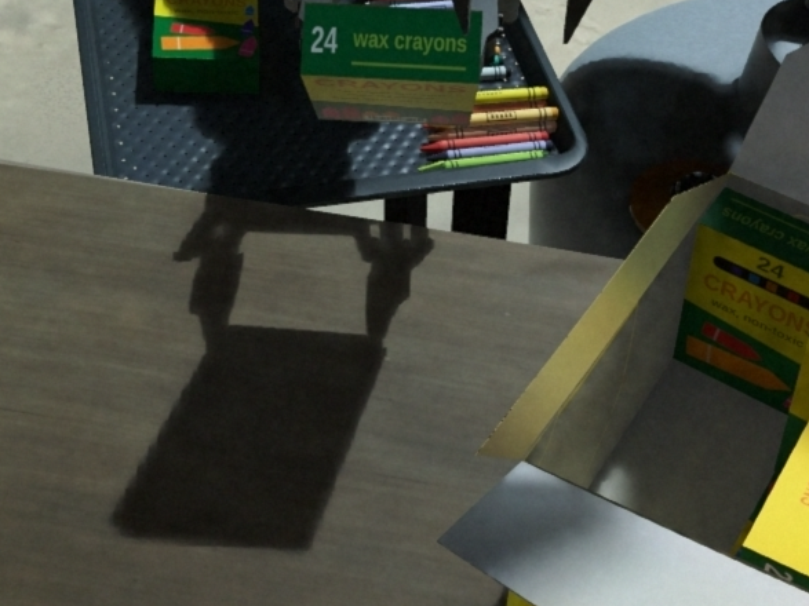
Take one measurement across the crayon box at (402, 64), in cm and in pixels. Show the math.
Physical size ≈ 6.8 cm
Edge pixels: (301, 59), (479, 68)
Size in pixels = √((479 − 301)² + (68 − 59)²) = 178 px
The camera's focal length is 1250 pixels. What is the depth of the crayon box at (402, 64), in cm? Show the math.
Distance from the camera = focal length × physical size / size in pixels = 1250 × 6.8 / 178 = 47.8 cm
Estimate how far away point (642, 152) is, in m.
0.946
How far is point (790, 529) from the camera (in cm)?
41.5
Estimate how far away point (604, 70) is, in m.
1.026
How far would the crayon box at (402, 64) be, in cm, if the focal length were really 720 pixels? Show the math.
Distance from the camera = focal length × physical size / size in pixels = 720 × 6.8 / 178 = 27.5 cm
